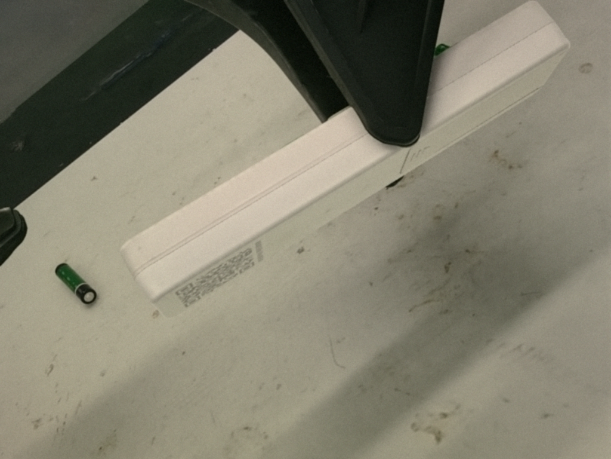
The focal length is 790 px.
Input: Is the green battery near column 83, row 295 more distant from the camera than 35 centimetres?
Output: yes
Input: Note to self: check how much farther the spot at column 174, row 9 is from the camera than the white remote control near column 327, row 157.
Output: 41.5 centimetres
Input: Is the spot at column 193, row 16 nearer than 50 centimetres to the camera or not?
Output: no
Input: Estimate the distance from the camera to the spot at column 391, row 146.
Output: 23.1 centimetres
Input: What's the depth of the spot at column 432, row 67 in this frame?
Output: 23.7 centimetres
